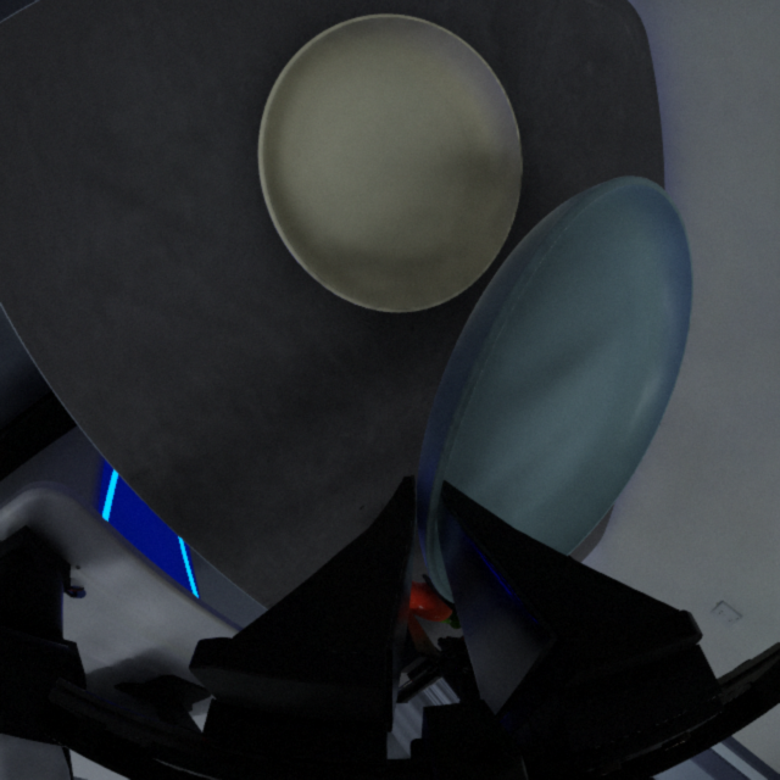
Query: How far should the fingers shift up or down, in the wrist frame, to be in line with the beige plate at [427, 159] (centimetres)? Count up as positive.
Result: 12.6
Query: How far do I need to slide sideways to line up with the beige plate at [427, 159] (centimetres)? Positive means left.
Result: -1.4
Query: Give the along-axis distance from the fingertip plane to the beige plate at [427, 159]. [centimetres]
Result: 18.0
